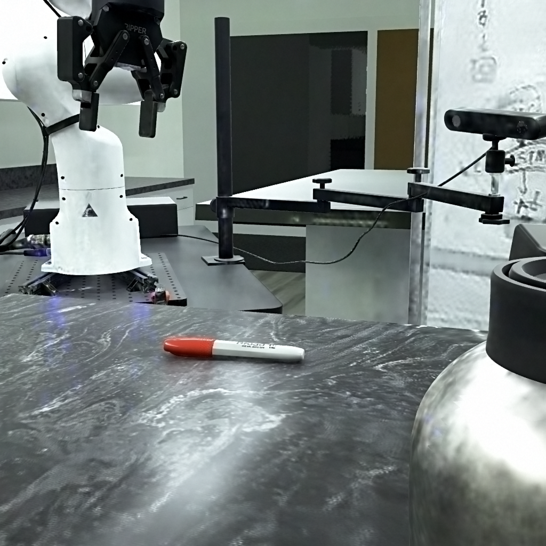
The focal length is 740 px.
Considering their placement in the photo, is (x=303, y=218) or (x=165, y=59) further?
(x=303, y=218)

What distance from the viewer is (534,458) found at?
265mm

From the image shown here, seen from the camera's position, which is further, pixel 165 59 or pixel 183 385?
pixel 165 59

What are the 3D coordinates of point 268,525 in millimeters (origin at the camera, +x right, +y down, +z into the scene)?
(-3, 143, 421)

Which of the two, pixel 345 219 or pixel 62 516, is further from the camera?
pixel 345 219

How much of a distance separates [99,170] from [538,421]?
1.041 metres

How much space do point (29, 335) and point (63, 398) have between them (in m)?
0.213

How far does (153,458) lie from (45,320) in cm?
41.2

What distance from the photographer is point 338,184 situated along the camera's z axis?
2.711m

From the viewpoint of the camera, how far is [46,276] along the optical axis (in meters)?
1.255

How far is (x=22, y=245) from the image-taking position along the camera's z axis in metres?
1.328

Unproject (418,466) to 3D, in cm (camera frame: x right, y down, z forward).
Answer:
(6.2, 8.2, 31.5)

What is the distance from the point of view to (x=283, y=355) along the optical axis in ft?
2.306

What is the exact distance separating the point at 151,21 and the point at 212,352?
341 millimetres

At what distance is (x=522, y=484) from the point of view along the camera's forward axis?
0.265 m

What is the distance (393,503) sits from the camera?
44.4cm

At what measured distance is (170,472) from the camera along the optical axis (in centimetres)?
48.6

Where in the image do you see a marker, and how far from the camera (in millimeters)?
(242, 352), 710 millimeters
